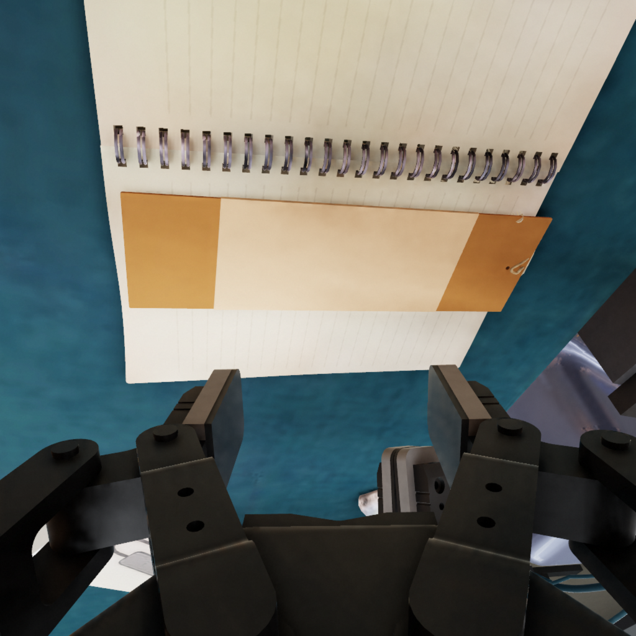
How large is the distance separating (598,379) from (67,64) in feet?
1.940

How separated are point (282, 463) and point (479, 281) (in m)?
0.214

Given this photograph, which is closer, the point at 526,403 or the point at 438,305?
the point at 438,305

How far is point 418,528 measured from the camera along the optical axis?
0.273 ft

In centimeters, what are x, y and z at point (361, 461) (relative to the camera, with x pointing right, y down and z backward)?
(3.5, 11.7, -44.3)

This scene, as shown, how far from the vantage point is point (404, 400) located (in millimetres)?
393

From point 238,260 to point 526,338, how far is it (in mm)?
210

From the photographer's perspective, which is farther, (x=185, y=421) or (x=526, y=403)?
(x=526, y=403)

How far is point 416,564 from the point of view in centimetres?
7.6

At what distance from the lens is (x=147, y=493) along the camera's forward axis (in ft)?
0.275

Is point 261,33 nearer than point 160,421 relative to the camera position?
Yes

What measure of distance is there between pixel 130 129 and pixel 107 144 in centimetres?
1.2

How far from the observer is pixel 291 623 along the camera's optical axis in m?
0.067

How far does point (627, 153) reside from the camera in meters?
0.273

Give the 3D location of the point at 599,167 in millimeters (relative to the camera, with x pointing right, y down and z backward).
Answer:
(143, -77, -276)

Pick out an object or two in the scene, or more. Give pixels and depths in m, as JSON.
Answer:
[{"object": "cardboard tag", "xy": [354, 249], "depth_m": 0.275}]

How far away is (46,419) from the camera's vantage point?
0.338 meters

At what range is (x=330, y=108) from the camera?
8.76 inches
